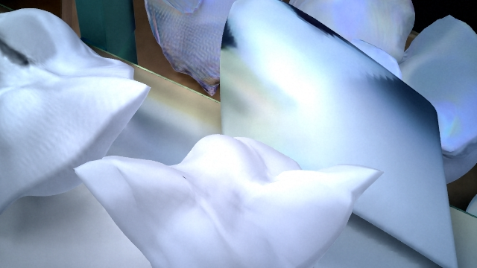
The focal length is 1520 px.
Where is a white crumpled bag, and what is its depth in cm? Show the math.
Position in the image: (261, 222)
Edge pixels: (98, 201), (356, 201)
Apparent size = 356 - 98 = 258 px
Real size: about 21.6 cm
Depth = focal length * real size / apparent size = 1520 * 21.6 / 258 = 127.3 cm
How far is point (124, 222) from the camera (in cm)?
129.4
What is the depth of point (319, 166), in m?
1.48
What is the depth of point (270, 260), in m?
1.30
